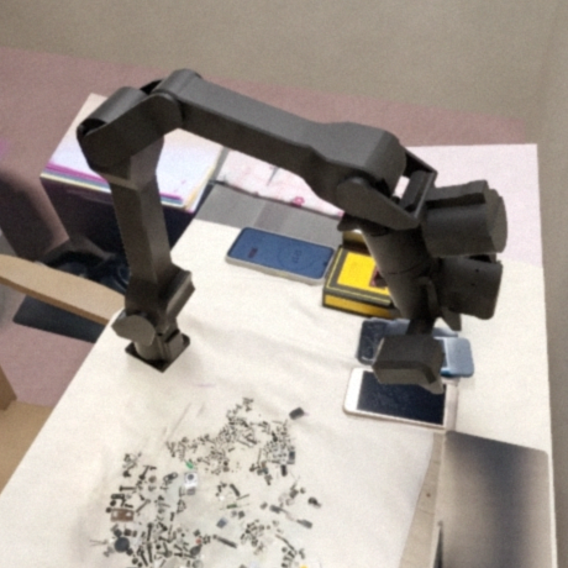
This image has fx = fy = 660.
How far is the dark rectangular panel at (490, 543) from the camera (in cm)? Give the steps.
Real span ≈ 13.8 cm
Edges: (431, 543), (551, 543)
Span in the image = 551 - 431 = 120 px
Distance from the camera = focal length * real span / span in the image = 660 * 13.8 / 120 = 75.9 cm
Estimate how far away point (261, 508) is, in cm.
77.7
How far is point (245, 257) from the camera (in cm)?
103.5
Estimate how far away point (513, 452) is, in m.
0.830
